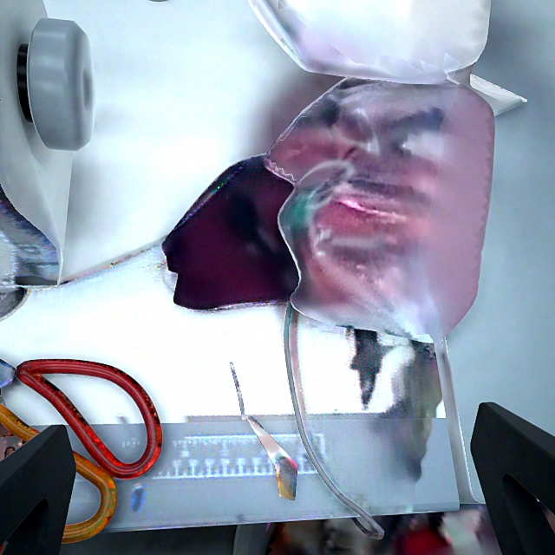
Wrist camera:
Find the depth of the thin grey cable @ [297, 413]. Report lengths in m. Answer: About 0.345 m.
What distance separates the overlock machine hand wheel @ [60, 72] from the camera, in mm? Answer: About 245 mm.
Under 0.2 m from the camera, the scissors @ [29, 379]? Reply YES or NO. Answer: NO.
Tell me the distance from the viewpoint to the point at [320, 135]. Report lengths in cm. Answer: About 35.5 cm.
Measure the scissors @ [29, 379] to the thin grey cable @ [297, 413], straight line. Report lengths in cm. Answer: About 17.0 cm.
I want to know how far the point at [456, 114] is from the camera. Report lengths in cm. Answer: About 37.3 cm.
